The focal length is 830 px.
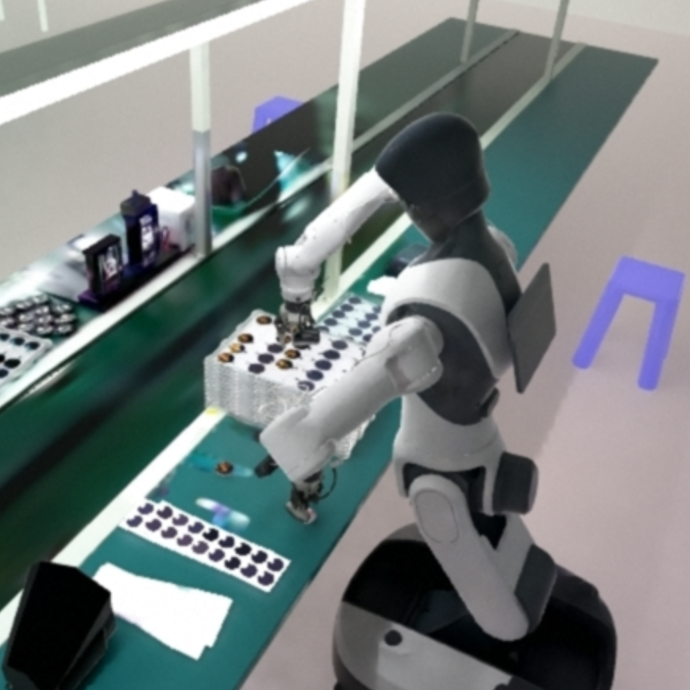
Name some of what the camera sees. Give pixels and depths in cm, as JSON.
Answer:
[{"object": "dark container", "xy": [83, 619], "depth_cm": 149.6}, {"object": "white paper", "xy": [176, 614], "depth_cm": 167.2}, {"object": "white sticker sheet", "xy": [233, 549], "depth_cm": 182.6}]

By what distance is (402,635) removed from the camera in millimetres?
2108

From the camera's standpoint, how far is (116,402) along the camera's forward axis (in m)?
2.20

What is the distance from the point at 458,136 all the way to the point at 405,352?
414 millimetres

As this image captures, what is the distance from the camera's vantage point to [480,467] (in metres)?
1.92

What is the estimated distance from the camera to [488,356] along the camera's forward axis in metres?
1.67

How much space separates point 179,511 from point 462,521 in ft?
2.15

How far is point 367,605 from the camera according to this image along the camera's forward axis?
7.714 feet

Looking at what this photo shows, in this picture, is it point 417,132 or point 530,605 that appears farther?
point 530,605

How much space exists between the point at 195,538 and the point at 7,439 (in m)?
0.59

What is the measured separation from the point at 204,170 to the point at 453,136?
51.61 inches

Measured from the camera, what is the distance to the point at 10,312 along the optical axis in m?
2.48

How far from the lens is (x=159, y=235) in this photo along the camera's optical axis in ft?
8.95

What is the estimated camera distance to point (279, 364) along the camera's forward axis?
213.1 centimetres

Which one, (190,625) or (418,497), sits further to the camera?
(418,497)

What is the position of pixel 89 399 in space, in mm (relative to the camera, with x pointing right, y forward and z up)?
(-686, 2205, -146)

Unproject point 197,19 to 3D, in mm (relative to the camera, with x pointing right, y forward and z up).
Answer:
(-236, 1327, 519)

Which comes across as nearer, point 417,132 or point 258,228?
point 417,132
